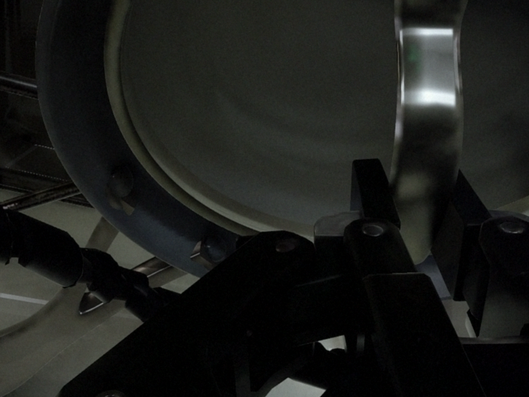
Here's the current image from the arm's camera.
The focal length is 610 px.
<question>Along the gripper's forward direction, how far do the fingertips have left to the stove grate in inches? Round it.</question>
<answer>About 3 in.</answer>
<question>side-to-side offset of the stove grate from fingertips
(in inches) Round it.</question>
<answer>Probably 5 in left.</answer>
